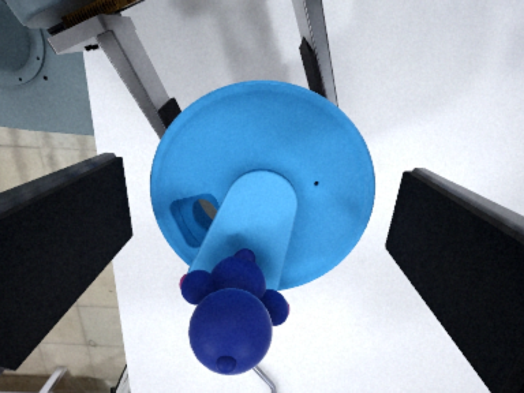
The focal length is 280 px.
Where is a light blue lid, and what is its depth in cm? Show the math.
Location: (269, 199)
Opposite edges: (180, 286), (331, 102)
Size in the image = √((331 − 180)² + (286 − 102)²) = 238 px
True size ≈ 7.3 cm
Depth = focal length × true size / size in the image = 280 × 7.3 / 238 = 8.6 cm
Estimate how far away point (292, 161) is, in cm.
9.4
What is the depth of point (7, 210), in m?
0.051
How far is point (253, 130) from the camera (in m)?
0.090
